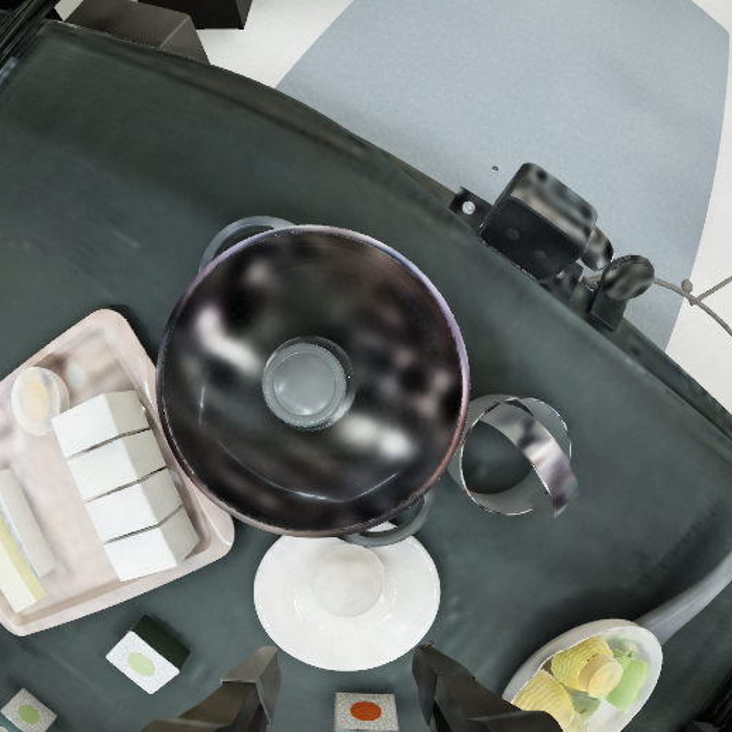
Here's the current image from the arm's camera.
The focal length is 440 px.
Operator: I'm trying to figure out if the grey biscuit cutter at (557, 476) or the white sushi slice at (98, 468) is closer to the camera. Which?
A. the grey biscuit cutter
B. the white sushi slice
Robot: A
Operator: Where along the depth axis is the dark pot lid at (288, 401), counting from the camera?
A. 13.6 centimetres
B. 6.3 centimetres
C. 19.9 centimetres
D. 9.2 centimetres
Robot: A
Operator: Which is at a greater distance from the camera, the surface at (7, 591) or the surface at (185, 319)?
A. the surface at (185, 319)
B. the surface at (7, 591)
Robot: B
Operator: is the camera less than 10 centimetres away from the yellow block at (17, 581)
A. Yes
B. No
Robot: B
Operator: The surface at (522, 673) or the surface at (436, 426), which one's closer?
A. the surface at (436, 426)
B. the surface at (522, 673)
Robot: A
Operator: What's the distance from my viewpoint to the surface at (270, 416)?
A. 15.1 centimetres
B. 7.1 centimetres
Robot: A
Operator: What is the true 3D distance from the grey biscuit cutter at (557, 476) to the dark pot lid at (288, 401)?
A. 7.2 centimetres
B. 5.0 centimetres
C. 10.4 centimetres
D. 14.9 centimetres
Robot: C
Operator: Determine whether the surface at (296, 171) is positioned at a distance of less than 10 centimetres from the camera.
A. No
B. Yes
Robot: A
